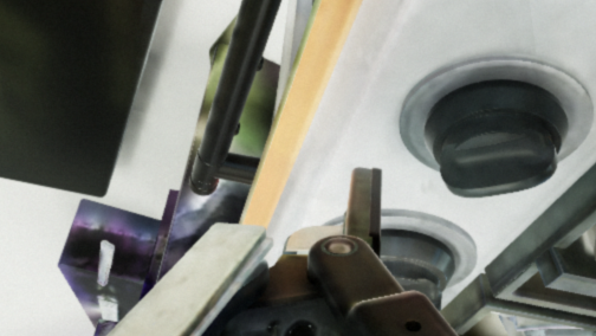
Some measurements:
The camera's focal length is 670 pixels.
Q: Figure out whether point (371,172) or point (1,251) is nearer the camera.
A: point (371,172)
Q: How far away from the viewer does the stove knob at (522,134) sit?
A: 157 millimetres
Q: What's the camera's distance to point (50,128)?
A: 1034 millimetres
Q: Which is closer to where the photo was taken from, point (556,196) or point (237,97)?
A: point (556,196)
Q: Identify whichever of point (305,286) and point (588,130) lies farther from the camera.
A: point (588,130)
Q: How far does the stove knob at (522,134) sit from point (305,286)?
A: 70 millimetres
